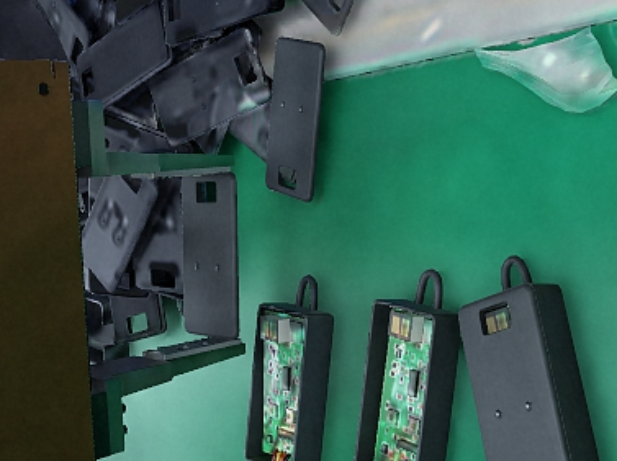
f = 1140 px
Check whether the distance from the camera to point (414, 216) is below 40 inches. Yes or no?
Yes.

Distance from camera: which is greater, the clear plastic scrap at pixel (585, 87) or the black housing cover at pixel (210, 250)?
The black housing cover.

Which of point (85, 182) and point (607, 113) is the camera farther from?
Point (85, 182).

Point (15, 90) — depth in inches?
Approximately 15.2 inches.

